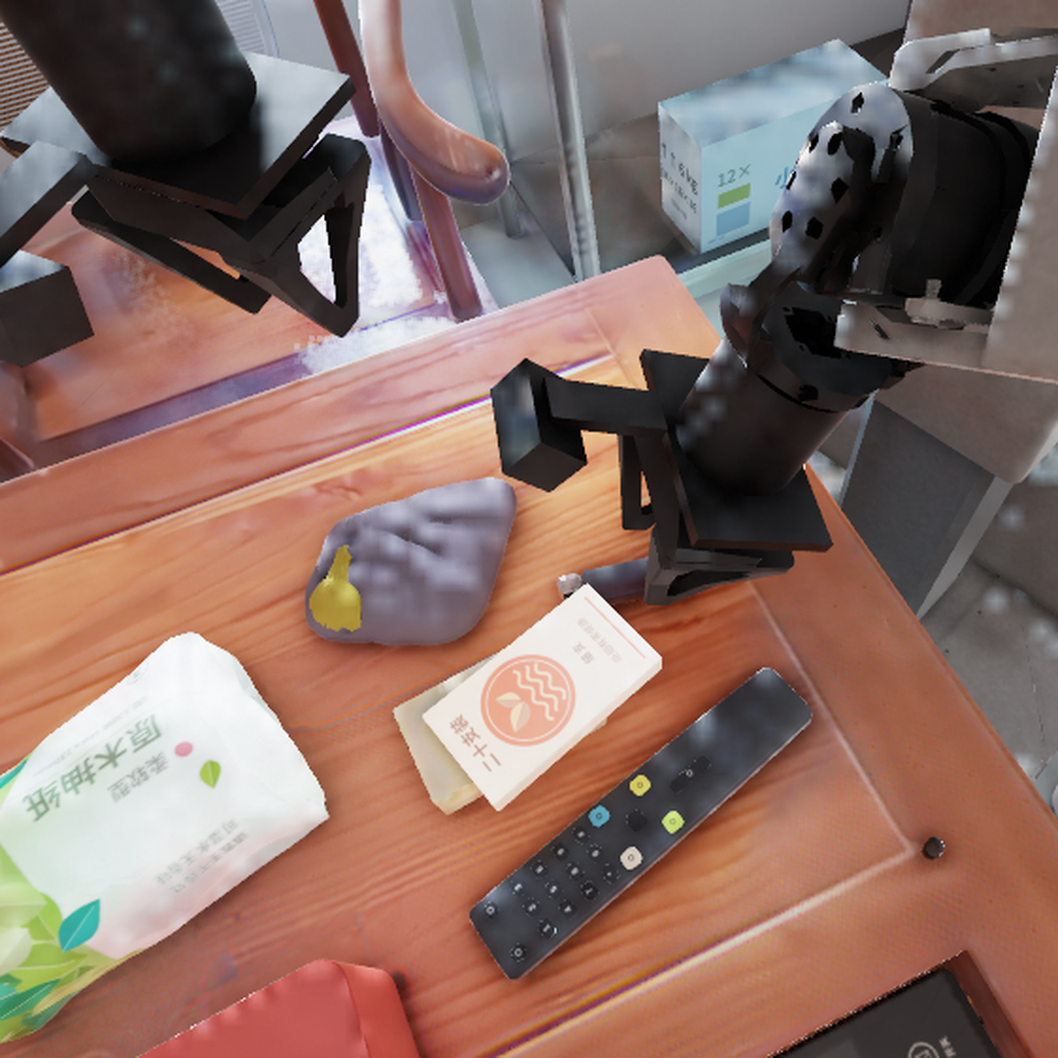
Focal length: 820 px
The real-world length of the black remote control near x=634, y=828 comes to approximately 17.8 cm.
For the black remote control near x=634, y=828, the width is 3.7 cm.
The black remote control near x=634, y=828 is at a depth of 36.6 cm.
